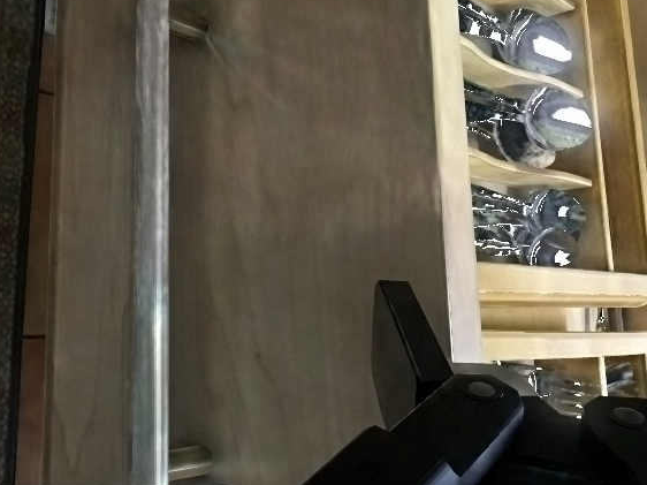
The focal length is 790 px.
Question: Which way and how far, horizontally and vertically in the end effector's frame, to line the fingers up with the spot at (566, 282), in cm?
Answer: right by 22.2 centimeters, down by 13.3 centimeters

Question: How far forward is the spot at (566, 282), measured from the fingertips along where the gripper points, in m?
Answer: 0.289 meters

